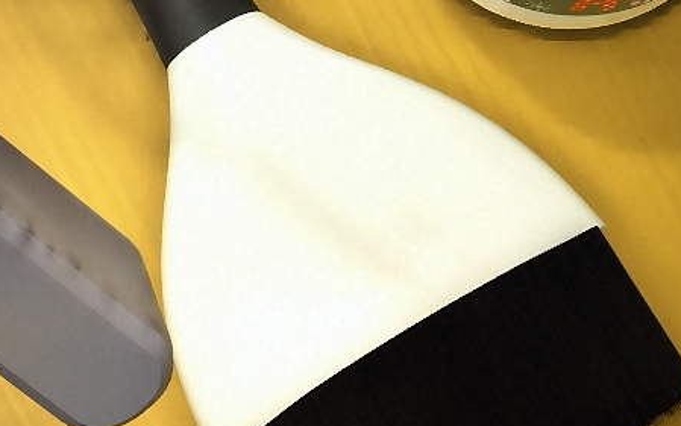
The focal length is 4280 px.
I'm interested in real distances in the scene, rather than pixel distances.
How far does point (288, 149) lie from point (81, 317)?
0.55m

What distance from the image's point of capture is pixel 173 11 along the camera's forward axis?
1.39m

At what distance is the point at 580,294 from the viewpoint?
136.6 cm

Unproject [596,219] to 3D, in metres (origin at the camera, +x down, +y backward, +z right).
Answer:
(0.002, -1.384, 0.083)

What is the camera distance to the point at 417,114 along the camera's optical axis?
138.8 centimetres

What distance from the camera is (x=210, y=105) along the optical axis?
1381 mm

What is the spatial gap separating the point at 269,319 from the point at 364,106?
0.08m

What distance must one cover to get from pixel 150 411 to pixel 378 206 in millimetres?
99

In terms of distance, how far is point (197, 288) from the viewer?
136.6 centimetres

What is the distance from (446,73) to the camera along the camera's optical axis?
55.86 inches

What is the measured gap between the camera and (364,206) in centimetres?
137.2

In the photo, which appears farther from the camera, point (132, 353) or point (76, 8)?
point (76, 8)

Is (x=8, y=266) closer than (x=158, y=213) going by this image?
Yes

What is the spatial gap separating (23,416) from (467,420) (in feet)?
0.47

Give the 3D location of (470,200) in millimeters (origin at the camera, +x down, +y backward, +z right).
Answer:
(-4, -1378, 42)

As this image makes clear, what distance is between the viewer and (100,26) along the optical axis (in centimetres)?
141.5

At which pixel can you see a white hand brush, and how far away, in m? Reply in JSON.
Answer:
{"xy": [410, 231], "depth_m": 1.371}
